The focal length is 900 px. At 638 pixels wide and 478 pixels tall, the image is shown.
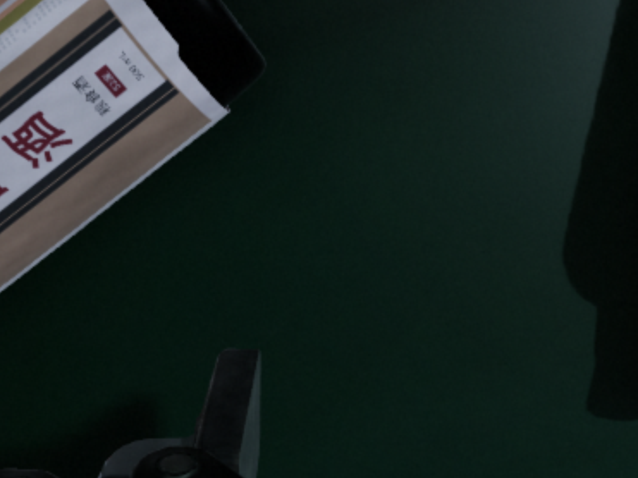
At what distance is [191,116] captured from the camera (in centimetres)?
28.7

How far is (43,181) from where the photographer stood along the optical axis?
0.28 metres

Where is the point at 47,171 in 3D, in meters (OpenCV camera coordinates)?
(-0.082, -0.020, 0.276)

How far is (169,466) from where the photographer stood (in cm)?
11.3

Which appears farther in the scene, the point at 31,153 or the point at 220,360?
the point at 31,153

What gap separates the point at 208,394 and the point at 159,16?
15.8cm

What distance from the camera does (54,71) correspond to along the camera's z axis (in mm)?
267

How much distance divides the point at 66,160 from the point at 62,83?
2.4 centimetres

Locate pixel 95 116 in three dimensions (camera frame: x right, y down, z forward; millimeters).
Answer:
(-66, -37, 272)

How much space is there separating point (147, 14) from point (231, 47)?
27mm

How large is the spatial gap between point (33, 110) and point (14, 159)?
1.6 cm

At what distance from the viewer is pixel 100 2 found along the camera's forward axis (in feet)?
0.87

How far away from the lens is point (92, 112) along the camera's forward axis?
271mm

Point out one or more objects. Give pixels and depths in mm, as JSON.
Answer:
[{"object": "black bottle", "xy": [78, 69], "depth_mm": 267}]

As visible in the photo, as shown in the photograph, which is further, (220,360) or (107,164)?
(107,164)

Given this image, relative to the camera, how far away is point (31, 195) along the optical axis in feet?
0.92

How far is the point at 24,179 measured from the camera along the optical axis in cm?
27.6
